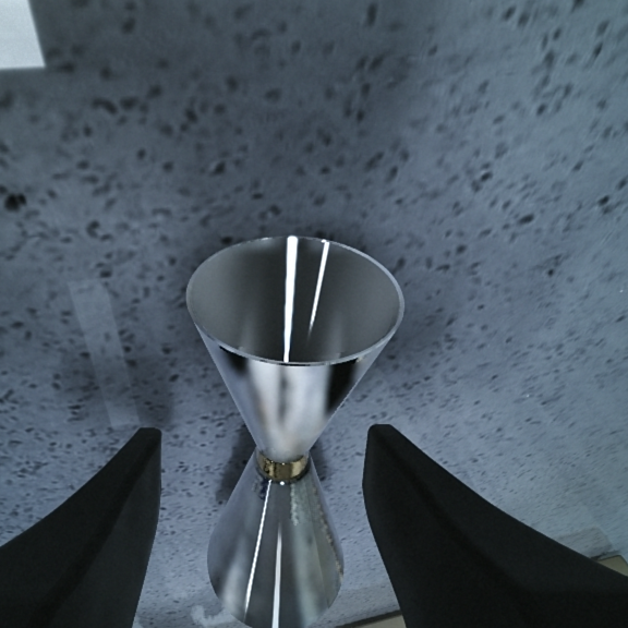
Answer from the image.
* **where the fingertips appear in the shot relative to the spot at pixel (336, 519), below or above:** Above
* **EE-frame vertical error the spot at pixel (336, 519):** 3.2 in down
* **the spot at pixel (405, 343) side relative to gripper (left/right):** Right
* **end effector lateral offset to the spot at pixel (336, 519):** 1.4 in right
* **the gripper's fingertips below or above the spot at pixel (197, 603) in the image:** Above
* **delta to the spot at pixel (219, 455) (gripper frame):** 0.5 in left / 0.9 in down / 1.2 in forward
